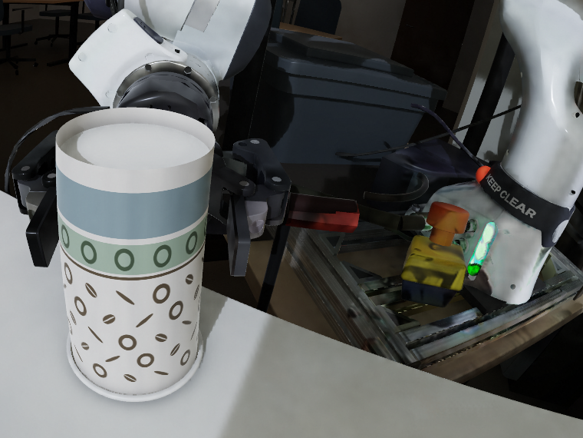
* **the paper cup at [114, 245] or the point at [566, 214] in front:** The paper cup at [114, 245]
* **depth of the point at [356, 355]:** 0.220 meters
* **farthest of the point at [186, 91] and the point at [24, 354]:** The point at [186, 91]
